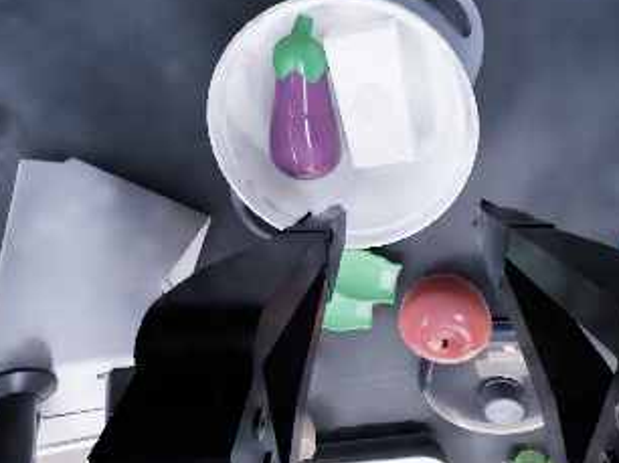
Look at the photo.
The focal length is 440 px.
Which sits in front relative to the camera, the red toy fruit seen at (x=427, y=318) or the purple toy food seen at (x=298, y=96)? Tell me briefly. The purple toy food is nearer the lens.
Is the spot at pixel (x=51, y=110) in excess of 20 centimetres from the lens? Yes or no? Yes.
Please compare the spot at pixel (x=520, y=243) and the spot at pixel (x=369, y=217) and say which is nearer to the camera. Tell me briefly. The spot at pixel (x=520, y=243), by the look of it.
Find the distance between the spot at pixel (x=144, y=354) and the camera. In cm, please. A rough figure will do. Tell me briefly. The depth is 8 centimetres.
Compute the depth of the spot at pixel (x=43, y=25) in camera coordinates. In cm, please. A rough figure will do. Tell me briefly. 25 centimetres or so.
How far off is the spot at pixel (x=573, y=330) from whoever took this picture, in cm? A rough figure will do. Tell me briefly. Its depth is about 10 centimetres.
